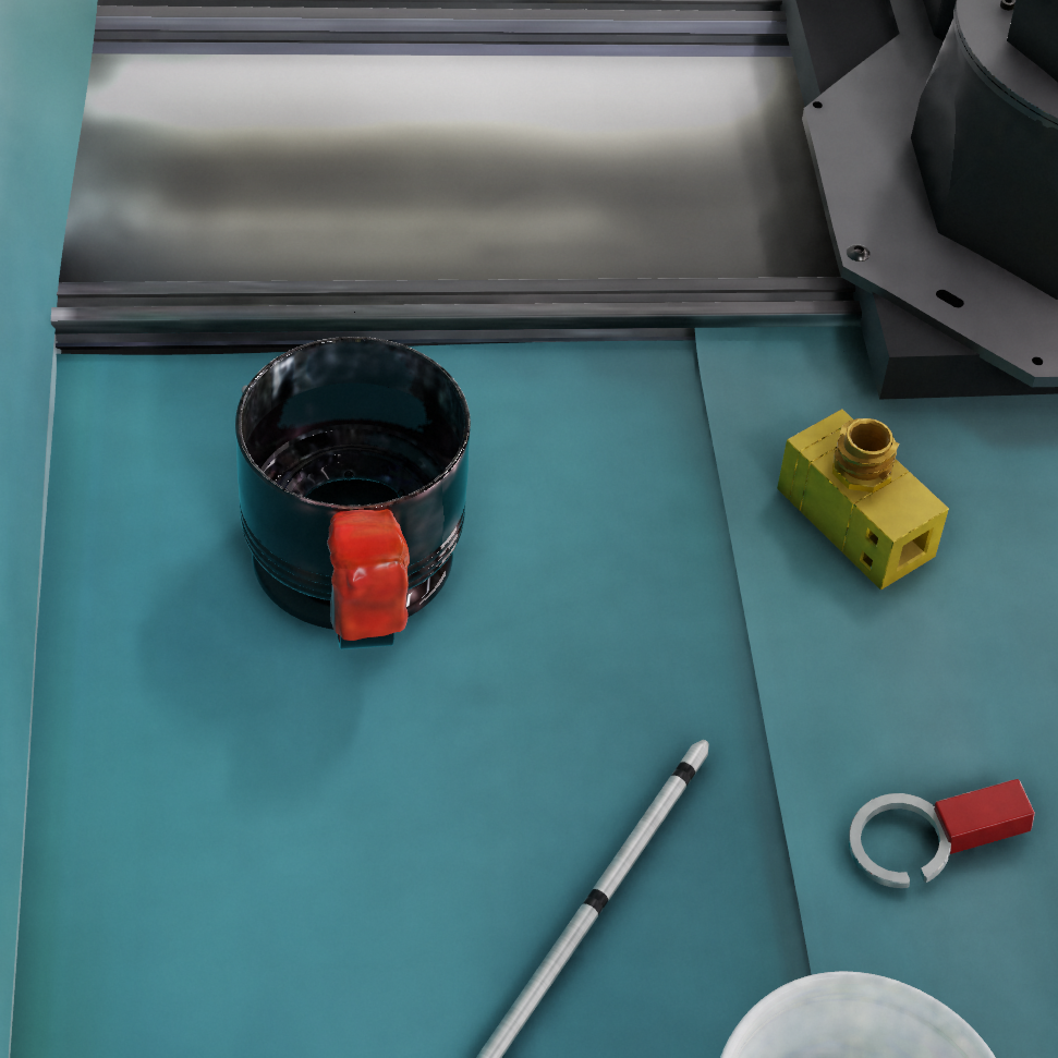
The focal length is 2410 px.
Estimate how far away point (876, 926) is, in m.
0.729
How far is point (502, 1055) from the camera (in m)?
0.684
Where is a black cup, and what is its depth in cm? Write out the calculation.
Pixel: (414, 423)
Endpoints: (238, 493), (466, 493)
Apparent span = 466 - 238 = 228 px
Actual span: about 7.1 cm
Distance = focal length * actual span / apparent span = 2410 * 7.1 / 228 = 75.0 cm
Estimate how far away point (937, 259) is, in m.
0.883
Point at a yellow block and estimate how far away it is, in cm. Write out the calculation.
Pixel: (861, 487)
Endpoints: (804, 429), (932, 558)
Apparent span = sqrt((932 - 804)^2 + (558 - 429)^2) = 182 px
Actual span: about 6.2 cm
Distance = focal length * actual span / apparent span = 2410 * 6.2 / 182 = 82.1 cm
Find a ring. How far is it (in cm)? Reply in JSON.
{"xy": [1002, 812], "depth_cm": 74.6}
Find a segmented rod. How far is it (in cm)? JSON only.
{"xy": [642, 838], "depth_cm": 73.5}
